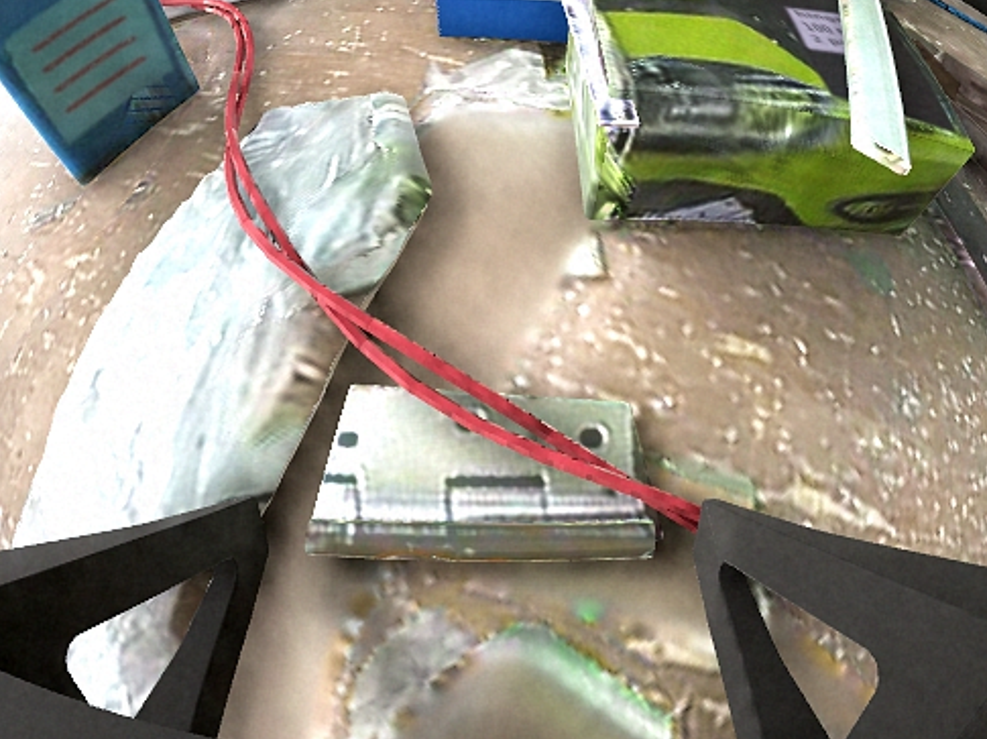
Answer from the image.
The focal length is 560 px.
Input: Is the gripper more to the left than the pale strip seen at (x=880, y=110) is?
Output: yes
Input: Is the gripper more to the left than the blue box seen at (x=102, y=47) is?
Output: no
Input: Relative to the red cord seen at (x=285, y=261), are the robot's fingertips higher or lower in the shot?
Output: lower
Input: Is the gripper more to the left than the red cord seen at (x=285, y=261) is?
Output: no
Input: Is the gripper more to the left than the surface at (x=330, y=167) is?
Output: no
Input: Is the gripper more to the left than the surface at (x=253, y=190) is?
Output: no
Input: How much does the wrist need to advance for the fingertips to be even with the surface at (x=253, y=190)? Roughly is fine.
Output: about 0.05 meters
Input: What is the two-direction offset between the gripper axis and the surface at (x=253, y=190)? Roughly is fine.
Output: 0.06 meters to the left; 0.07 meters up
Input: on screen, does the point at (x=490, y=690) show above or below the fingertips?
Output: below
